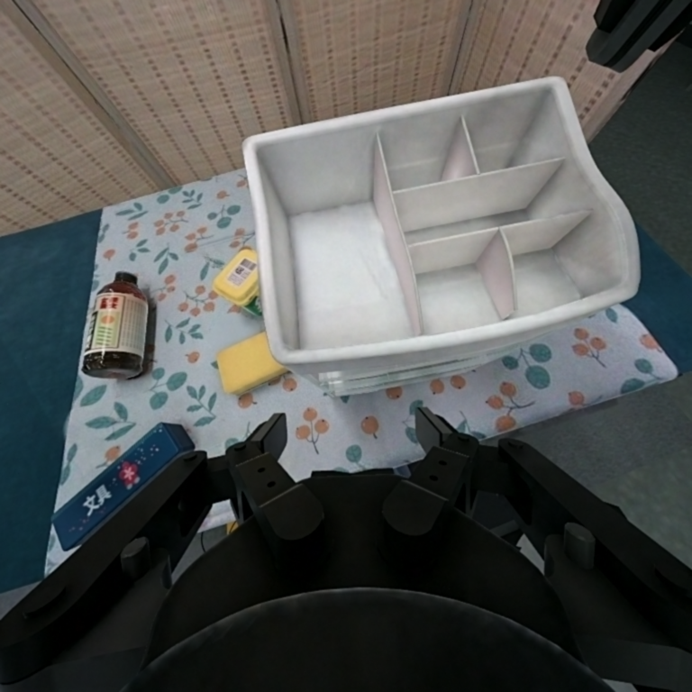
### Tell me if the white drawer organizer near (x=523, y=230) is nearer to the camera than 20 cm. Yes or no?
Yes

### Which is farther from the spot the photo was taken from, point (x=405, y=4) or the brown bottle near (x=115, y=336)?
point (x=405, y=4)

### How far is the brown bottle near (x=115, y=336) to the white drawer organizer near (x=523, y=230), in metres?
0.514

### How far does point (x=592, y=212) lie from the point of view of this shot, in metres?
0.130

